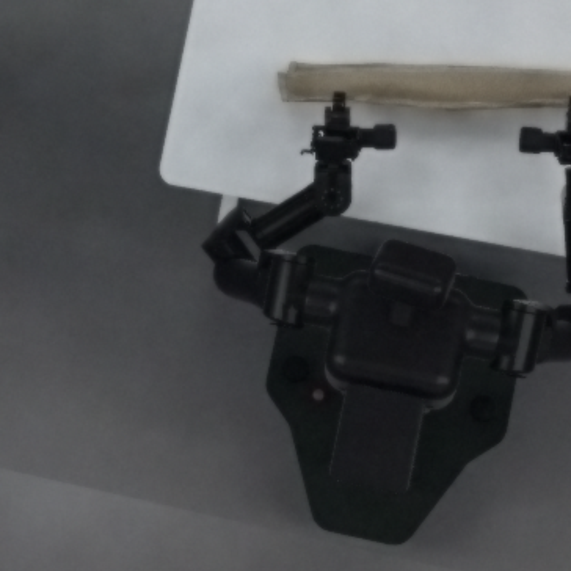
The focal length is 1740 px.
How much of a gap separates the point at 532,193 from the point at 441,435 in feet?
2.38

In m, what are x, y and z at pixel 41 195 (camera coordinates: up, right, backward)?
(0.248, -0.670, -4.755)

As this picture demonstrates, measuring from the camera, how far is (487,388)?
4.32 m

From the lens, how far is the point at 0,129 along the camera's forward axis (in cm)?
478.3

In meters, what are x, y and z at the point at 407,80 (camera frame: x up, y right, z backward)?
(0.463, 0.275, -3.927)

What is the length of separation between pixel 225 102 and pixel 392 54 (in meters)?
0.40

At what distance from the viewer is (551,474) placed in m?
4.60

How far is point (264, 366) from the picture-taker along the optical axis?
183.78 inches

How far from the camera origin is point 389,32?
12.974 ft

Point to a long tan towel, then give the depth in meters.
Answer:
[449,80], 3.923 meters

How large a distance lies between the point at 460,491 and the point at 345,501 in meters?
0.43

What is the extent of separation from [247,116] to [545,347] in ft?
3.18

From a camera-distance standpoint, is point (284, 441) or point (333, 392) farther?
point (284, 441)

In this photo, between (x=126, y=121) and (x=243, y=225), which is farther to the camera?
(x=126, y=121)

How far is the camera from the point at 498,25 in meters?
3.94

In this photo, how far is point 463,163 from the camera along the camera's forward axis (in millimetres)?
3914

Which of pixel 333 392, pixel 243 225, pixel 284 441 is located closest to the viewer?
pixel 243 225

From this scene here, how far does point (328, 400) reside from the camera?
14.217 feet
